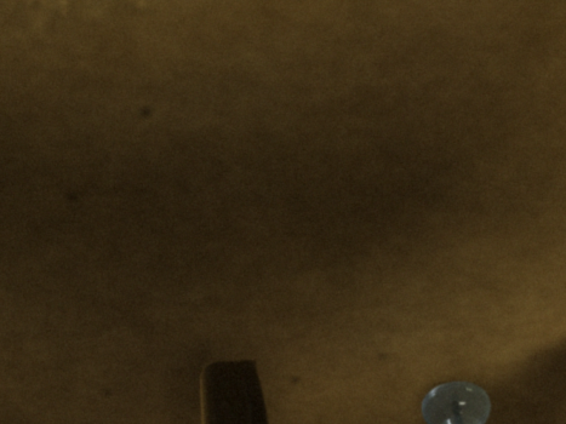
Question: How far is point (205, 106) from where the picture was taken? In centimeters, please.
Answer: 15.3

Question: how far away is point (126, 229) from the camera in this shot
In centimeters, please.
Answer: 16.4

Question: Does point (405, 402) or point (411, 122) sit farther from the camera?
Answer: point (405, 402)

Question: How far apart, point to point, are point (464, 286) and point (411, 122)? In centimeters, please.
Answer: 2.7

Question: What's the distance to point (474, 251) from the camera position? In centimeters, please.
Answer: 17.0

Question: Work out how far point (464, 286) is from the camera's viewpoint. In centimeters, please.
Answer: 17.4

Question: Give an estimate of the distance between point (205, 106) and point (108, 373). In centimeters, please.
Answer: 4.6

